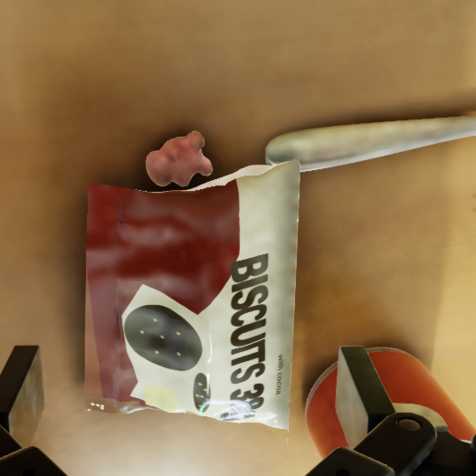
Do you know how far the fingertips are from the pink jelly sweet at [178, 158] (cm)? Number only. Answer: 6.1
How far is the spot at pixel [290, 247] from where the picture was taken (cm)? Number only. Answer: 22.1
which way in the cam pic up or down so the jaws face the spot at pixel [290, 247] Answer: up
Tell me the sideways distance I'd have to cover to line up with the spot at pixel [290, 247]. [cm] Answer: right: 3.1
